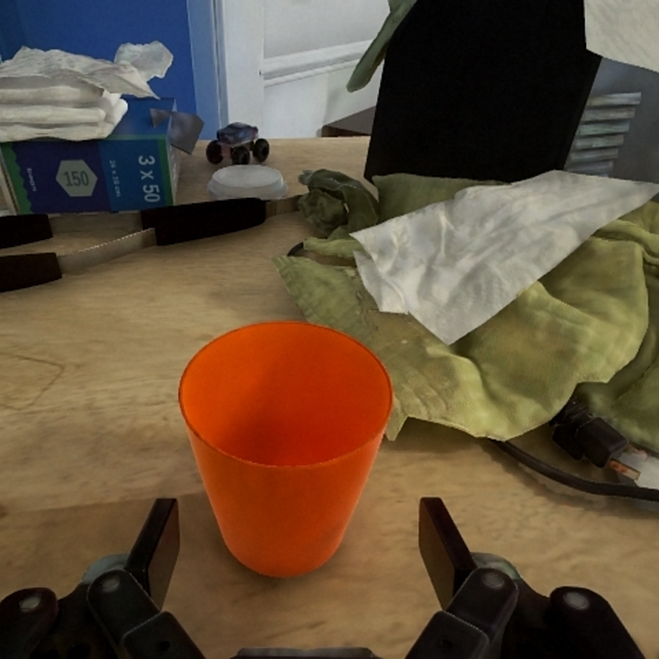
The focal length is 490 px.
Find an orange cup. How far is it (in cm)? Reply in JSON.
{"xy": [313, 398], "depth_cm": 22.1}
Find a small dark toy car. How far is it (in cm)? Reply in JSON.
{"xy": [235, 144], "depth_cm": 59.7}
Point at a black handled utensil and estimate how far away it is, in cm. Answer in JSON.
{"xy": [210, 220], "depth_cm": 44.6}
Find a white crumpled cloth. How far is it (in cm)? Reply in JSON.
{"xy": [72, 83], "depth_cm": 44.4}
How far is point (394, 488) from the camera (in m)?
0.238
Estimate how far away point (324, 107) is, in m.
1.334
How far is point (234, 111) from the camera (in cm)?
104.2
